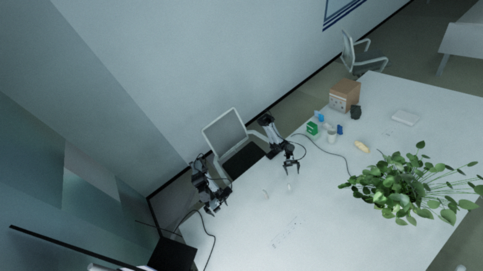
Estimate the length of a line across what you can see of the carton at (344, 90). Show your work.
Physical size ≈ 30.4 cm
Edge pixels: (339, 111), (348, 79)
Size in the image = √((348 − 339)² + (111 − 79)²) = 33 px
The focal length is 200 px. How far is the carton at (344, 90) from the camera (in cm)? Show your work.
Depth = focal length × physical size ÷ size in the image = 200 × 30.4 ÷ 33 = 184.2 cm
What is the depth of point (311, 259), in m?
1.22
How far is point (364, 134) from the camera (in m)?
1.69
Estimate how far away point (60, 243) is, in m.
0.79
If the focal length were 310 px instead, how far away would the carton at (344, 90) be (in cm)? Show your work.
Depth = focal length × physical size ÷ size in the image = 310 × 30.4 ÷ 33 = 285.6 cm
